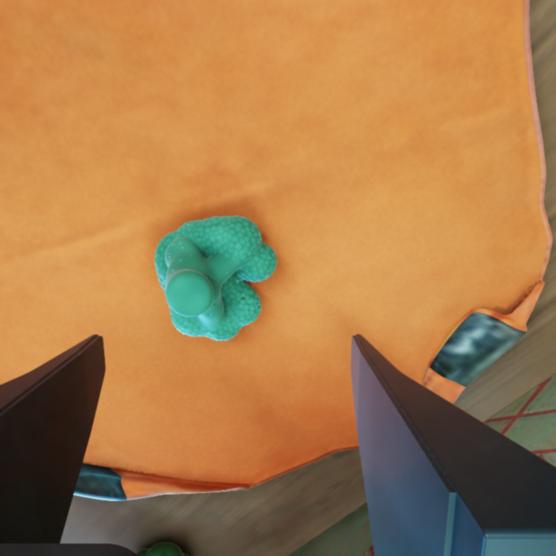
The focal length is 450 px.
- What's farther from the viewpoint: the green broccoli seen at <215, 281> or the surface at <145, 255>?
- the surface at <145, 255>
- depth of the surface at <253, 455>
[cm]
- 26.1cm
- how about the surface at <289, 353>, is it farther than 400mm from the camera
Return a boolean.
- false
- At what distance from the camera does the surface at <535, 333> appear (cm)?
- 23.9cm
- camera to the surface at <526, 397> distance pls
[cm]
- 26.2cm
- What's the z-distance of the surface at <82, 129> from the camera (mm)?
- 176mm
